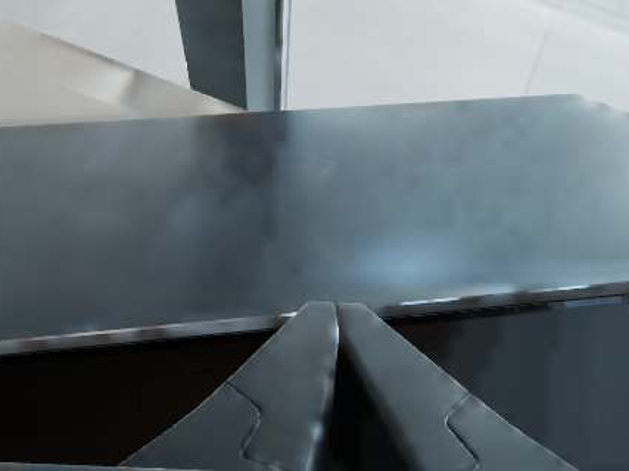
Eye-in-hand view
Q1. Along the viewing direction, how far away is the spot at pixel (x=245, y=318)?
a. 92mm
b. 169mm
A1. b.

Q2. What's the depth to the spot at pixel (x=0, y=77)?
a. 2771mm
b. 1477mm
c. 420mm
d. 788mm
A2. c.

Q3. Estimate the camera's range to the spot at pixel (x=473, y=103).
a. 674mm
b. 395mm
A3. b.

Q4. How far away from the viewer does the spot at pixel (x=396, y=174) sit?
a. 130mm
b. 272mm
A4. b.

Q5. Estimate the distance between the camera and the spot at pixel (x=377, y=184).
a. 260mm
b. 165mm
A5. a.

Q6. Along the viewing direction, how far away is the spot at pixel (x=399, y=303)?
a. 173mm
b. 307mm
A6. a.

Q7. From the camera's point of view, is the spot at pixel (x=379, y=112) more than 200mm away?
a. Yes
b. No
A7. a.

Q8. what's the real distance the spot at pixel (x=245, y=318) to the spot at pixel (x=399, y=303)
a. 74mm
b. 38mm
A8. b.

